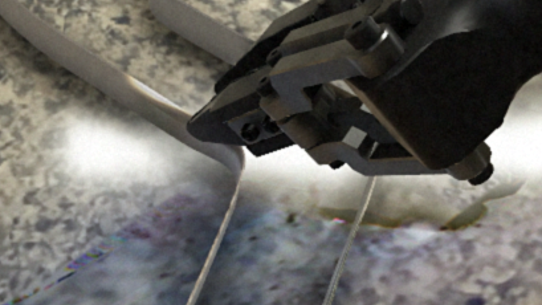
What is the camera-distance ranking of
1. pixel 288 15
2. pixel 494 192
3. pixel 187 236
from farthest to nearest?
pixel 494 192 → pixel 187 236 → pixel 288 15

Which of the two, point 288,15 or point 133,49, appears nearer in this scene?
point 288,15

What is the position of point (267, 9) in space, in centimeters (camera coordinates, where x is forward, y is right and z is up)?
(31.2, -0.1, 6.3)

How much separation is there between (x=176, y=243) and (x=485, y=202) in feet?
0.400

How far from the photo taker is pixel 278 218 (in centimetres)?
25.7

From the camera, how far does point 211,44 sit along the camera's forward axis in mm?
288

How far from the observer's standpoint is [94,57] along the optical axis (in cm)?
26.0

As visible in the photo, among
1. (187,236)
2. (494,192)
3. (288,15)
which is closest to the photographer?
(288,15)

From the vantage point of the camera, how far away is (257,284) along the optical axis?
24.3 cm

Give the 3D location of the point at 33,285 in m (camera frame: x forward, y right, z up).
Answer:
(0.231, -0.073, -0.042)

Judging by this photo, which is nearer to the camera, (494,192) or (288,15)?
(288,15)

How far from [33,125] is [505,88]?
18.2cm

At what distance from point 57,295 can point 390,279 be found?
111mm

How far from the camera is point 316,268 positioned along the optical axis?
249mm

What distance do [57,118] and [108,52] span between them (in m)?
0.036

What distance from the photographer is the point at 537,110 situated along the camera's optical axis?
0.307m

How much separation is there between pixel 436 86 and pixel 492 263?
151 millimetres

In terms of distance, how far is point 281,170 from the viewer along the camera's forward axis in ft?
0.881

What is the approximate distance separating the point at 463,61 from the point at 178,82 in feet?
0.554

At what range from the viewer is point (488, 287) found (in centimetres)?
25.5

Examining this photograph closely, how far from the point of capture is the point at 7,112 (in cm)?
26.4

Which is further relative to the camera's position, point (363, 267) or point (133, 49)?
point (133, 49)

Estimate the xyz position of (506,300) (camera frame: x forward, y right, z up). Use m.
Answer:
(0.254, 0.087, -0.055)
